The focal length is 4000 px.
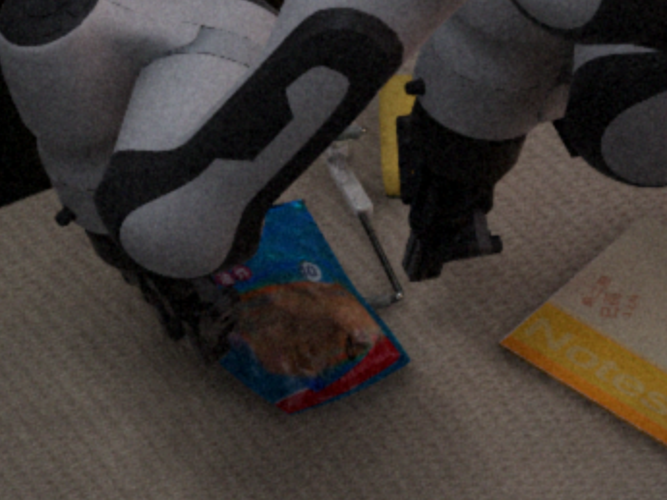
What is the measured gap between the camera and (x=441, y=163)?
2.541 metres

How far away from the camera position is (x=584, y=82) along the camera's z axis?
2.392 meters

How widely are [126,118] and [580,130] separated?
0.273 metres

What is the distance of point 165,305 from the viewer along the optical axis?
2566 millimetres

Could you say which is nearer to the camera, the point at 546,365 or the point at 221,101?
the point at 221,101

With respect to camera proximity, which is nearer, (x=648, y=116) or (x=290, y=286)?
(x=648, y=116)

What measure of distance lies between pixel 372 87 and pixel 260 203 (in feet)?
0.387

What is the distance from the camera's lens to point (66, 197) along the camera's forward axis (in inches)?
96.98

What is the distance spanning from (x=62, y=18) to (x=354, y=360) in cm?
40.1

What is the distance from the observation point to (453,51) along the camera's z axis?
247.6 centimetres

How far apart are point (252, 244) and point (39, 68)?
0.166m

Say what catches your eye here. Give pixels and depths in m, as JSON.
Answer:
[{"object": "silver wire stand", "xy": [333, 163], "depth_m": 2.807}, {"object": "notebook", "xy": [635, 340], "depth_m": 2.665}]

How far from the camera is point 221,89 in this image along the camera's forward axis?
7.669 feet

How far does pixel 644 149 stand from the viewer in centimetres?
238.5

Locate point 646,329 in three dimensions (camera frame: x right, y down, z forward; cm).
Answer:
(20.8, 5.3, 267.1)

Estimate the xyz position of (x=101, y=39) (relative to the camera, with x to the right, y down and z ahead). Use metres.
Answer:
(-0.137, -0.124, 2.355)

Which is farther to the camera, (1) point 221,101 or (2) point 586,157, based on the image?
(2) point 586,157

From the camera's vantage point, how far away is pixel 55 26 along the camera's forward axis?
234.9 centimetres
